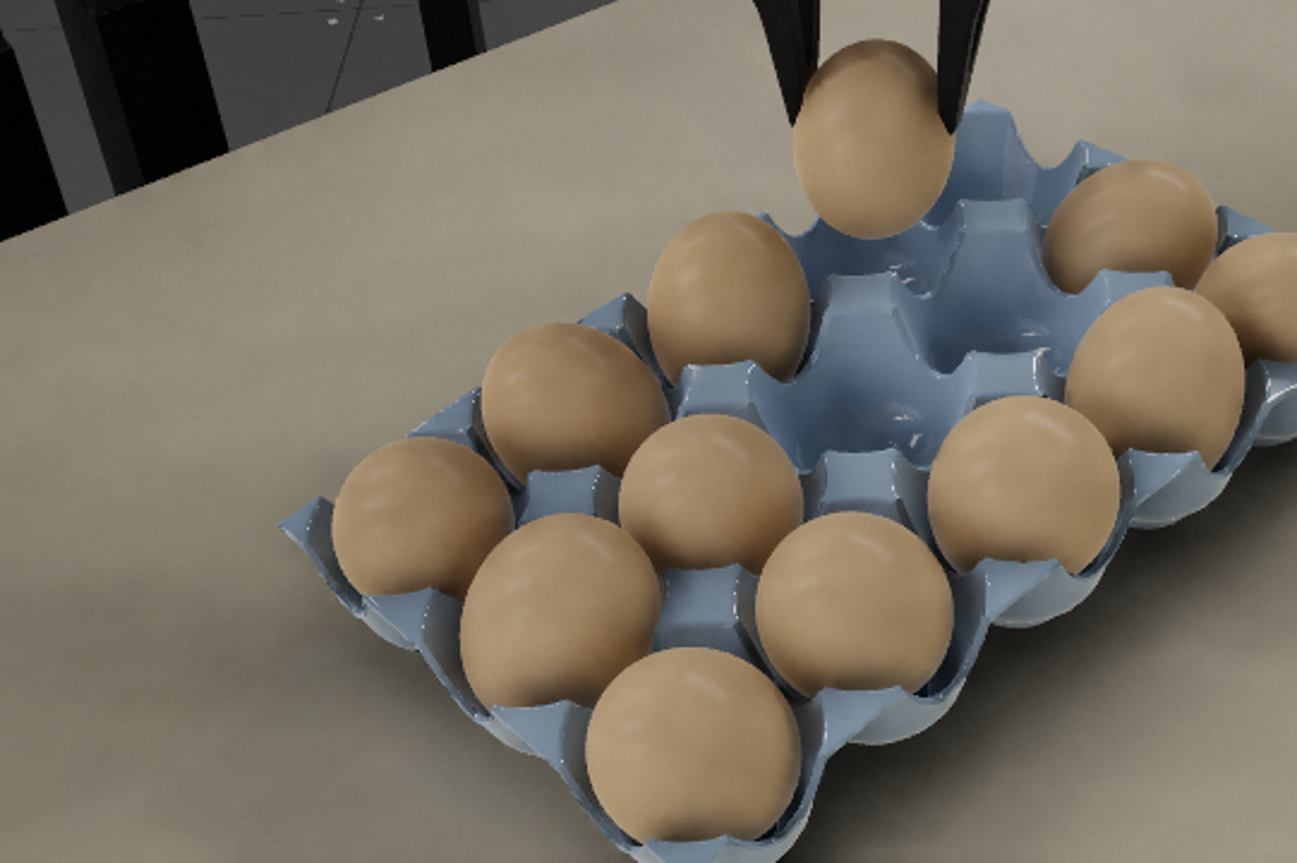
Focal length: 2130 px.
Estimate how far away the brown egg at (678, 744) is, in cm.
42.6
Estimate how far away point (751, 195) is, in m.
0.631
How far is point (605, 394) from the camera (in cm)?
48.8
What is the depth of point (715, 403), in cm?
49.3
